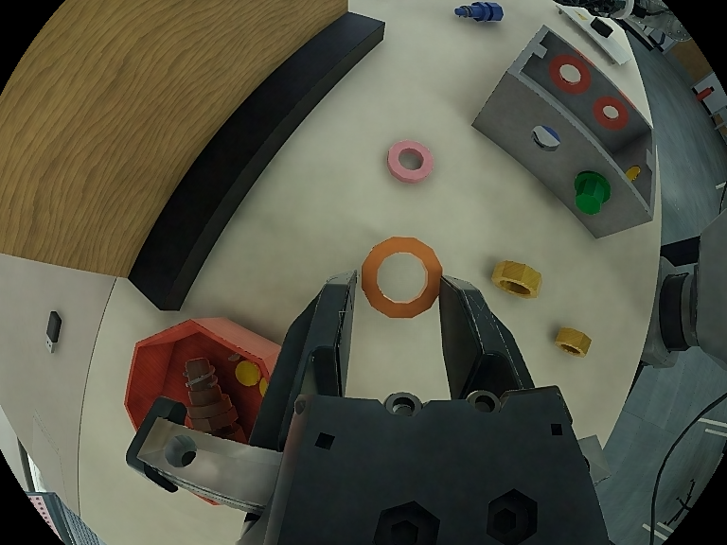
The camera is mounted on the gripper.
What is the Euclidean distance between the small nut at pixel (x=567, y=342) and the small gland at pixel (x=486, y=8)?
approximately 30.3 centimeters
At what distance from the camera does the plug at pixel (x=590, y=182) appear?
approximately 12.2 centimeters
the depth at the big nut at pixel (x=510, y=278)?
approximately 12.8 centimeters
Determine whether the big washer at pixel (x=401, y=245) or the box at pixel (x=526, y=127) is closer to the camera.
the big washer
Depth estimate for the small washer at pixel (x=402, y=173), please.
approximately 15.0 centimeters
